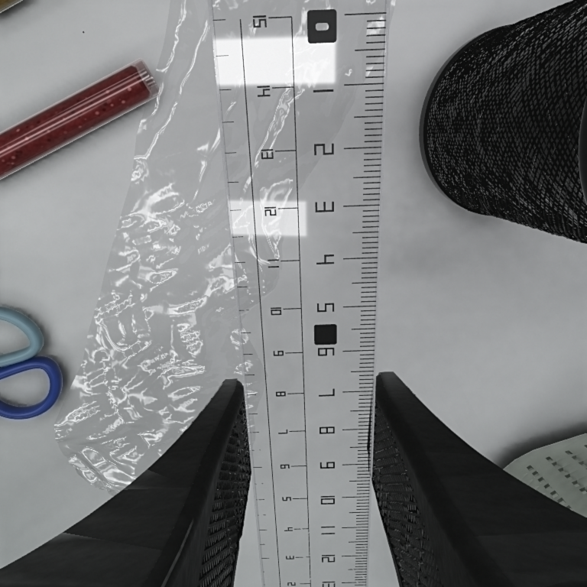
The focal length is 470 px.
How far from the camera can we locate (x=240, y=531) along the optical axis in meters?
0.10

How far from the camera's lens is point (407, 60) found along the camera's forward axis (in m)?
0.20

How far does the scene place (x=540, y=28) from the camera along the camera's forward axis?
0.15 m

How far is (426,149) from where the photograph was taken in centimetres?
21.1

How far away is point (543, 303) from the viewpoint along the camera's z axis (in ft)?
0.83

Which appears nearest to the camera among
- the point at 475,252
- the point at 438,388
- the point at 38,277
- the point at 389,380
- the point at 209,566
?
the point at 209,566

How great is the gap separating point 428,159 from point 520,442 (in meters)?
0.18

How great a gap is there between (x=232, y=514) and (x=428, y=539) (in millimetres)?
41

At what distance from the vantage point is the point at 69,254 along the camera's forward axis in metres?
0.21

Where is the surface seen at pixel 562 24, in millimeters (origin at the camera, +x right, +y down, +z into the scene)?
(78, -78, 136)

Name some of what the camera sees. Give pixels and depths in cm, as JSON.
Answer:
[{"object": "blue scissors", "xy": [21, 358], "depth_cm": 21.6}, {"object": "clear ruler", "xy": [330, 219], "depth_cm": 8.6}, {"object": "red glitter glue tube", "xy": [79, 117], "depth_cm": 18.1}]

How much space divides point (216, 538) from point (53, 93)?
0.608 feet

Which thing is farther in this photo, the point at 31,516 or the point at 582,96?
the point at 31,516

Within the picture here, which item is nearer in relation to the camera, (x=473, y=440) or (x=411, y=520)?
(x=411, y=520)

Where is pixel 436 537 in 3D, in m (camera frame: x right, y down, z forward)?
(0.019, 0.033, 0.064)

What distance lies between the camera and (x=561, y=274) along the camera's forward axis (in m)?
0.25

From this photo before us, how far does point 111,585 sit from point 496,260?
23.2 centimetres

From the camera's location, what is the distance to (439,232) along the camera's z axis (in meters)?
0.23
